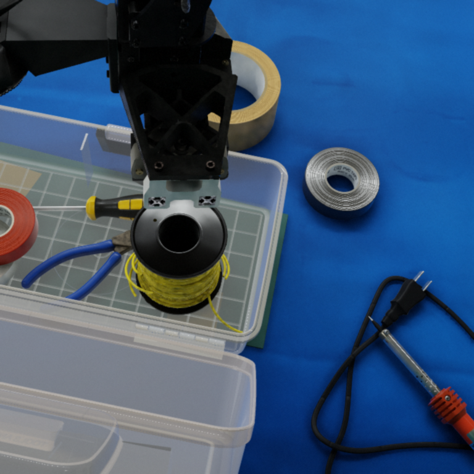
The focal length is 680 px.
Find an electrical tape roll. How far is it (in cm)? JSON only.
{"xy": [358, 176], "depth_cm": 69.1}
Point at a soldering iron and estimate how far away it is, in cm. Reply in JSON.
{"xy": [449, 410], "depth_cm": 58.2}
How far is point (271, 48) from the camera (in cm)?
78.8
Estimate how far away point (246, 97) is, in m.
0.75
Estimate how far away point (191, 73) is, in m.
0.39
